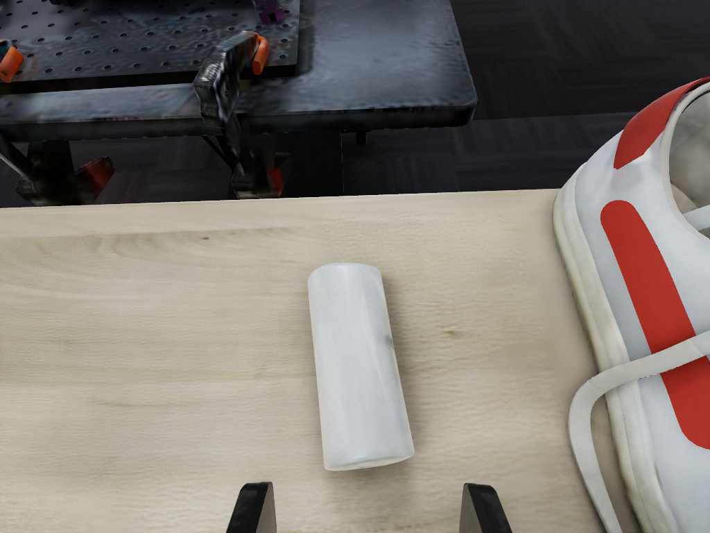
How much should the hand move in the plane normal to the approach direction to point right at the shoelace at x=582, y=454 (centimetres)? right: 9.0 centimetres, down: 2.6 centimetres
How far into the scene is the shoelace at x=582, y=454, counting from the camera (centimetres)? 14.0 centimetres
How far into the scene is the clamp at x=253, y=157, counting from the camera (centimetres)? 31.9 centimetres
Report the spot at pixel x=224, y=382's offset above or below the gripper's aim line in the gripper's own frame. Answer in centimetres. down: 1.0 centimetres
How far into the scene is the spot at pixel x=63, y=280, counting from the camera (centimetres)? 18.7 centimetres
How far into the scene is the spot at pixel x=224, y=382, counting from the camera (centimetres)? 16.0 centimetres
